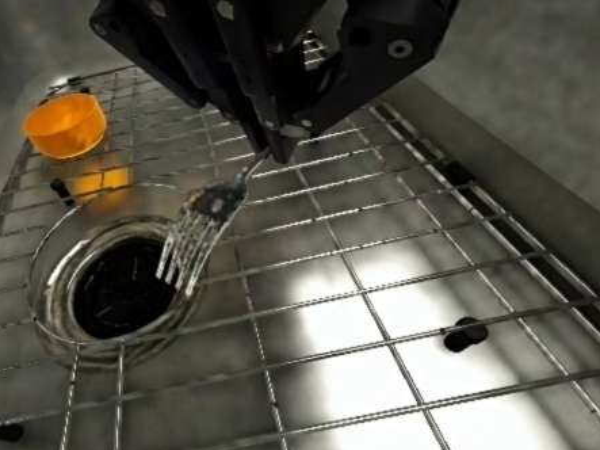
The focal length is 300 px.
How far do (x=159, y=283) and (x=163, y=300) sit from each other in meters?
0.019

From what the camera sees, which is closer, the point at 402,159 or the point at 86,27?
the point at 402,159

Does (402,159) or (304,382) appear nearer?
(304,382)

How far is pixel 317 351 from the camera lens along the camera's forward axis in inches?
7.02

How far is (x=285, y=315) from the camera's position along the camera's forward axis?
19.1cm

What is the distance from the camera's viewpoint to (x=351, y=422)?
13.6 centimetres

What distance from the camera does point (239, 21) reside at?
83mm

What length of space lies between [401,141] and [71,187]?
0.297 metres

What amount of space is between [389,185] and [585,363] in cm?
13.8

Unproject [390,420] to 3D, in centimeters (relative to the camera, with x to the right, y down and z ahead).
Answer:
(3.7, 9.3, 16.1)

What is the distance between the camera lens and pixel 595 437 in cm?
16.7

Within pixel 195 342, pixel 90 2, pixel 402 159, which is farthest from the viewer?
pixel 90 2

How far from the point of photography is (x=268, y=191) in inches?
10.14

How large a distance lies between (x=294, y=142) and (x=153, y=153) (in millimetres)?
190

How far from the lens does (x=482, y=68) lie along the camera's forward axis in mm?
236

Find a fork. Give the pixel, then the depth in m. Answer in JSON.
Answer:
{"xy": [220, 191], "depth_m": 0.137}

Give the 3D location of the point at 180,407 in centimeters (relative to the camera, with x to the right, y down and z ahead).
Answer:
(-6.7, 10.0, 15.1)

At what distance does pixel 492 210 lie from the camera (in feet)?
0.768
